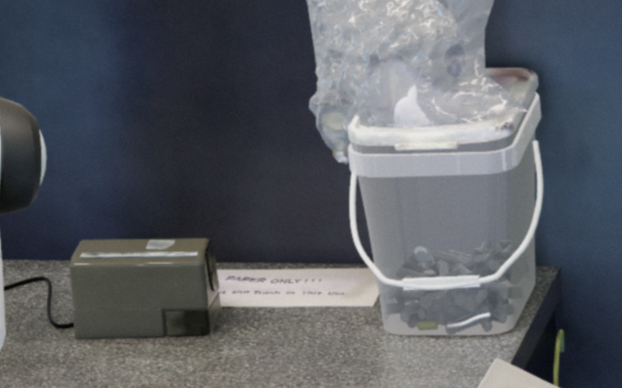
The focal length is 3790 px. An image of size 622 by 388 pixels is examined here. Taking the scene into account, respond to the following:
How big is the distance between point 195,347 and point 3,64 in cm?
47.5

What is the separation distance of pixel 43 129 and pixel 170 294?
350mm

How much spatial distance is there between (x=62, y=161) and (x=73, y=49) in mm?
143

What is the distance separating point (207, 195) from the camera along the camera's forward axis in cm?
452.1

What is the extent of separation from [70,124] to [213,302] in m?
0.337

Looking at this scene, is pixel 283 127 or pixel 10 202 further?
pixel 283 127

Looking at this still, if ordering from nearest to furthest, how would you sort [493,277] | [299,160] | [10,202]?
1. [10,202]
2. [493,277]
3. [299,160]

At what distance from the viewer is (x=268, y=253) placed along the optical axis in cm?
452.6

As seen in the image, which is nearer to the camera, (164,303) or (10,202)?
(10,202)

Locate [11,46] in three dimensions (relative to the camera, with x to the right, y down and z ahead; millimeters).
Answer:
(-357, -176, 4519)

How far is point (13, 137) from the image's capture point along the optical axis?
3396 millimetres

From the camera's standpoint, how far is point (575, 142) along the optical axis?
14.385 feet

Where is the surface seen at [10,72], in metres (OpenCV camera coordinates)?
(-0.359, -0.146, 4.530)

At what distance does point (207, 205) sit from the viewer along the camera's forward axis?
14.845 feet

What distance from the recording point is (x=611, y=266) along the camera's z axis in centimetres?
442.5

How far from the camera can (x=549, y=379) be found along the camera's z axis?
443.5 cm

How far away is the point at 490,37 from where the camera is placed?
14.330 feet
